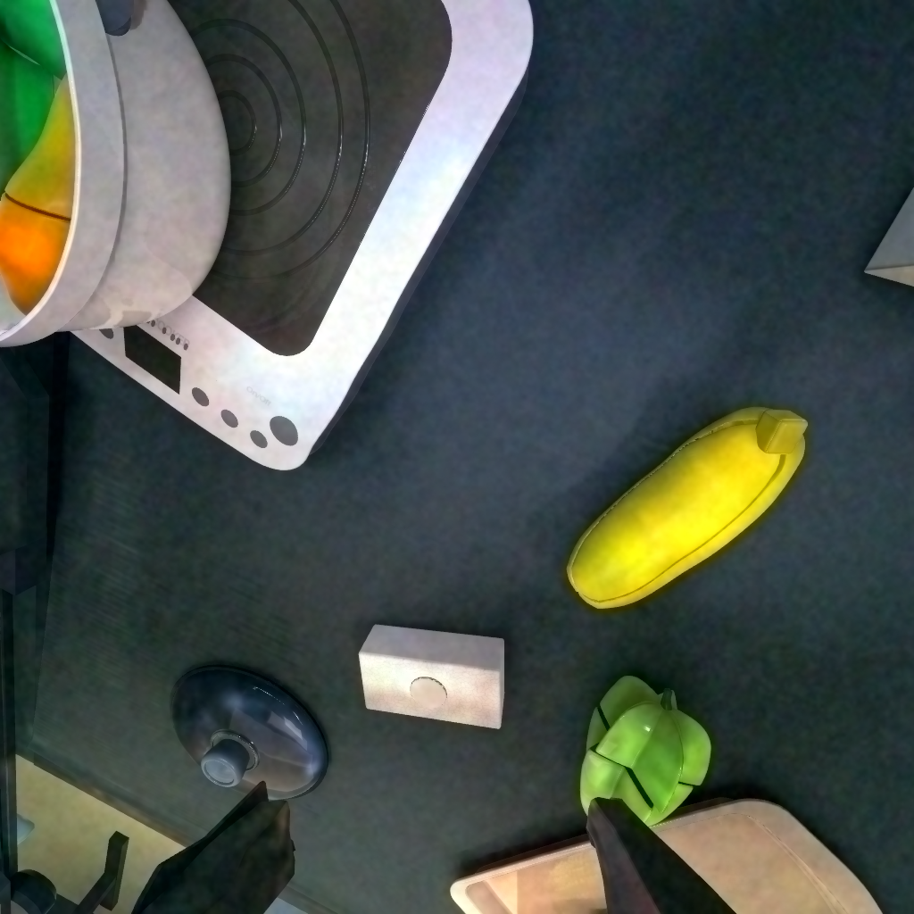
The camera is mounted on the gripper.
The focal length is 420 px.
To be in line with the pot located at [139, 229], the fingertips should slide 3.1in to the left.
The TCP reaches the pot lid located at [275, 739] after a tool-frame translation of 4.3in to the left, 5.6in down and 6.3in forward.
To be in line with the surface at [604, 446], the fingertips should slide 2.5in to the right.
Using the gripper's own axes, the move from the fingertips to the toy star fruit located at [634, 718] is 3.1in to the right, 2.6in down and 3.7in forward.
